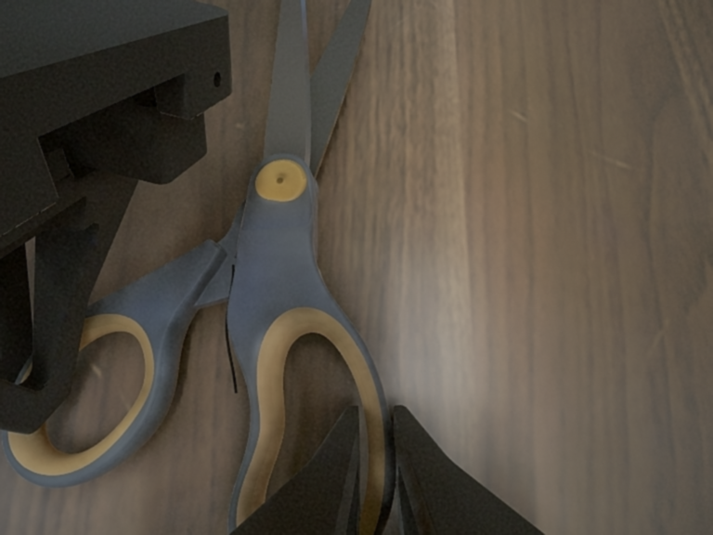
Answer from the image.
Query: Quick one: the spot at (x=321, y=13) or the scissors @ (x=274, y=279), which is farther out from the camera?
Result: spot at (x=321, y=13)
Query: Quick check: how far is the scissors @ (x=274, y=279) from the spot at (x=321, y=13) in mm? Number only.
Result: 114
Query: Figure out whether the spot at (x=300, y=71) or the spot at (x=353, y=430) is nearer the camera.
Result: spot at (x=353, y=430)
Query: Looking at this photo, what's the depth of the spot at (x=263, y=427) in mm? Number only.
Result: 102
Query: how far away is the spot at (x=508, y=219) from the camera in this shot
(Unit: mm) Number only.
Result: 135
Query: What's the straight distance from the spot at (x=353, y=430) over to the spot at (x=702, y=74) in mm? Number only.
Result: 173
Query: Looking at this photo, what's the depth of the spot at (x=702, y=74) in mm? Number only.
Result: 147
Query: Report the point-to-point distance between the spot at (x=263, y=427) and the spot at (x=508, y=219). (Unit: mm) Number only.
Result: 98
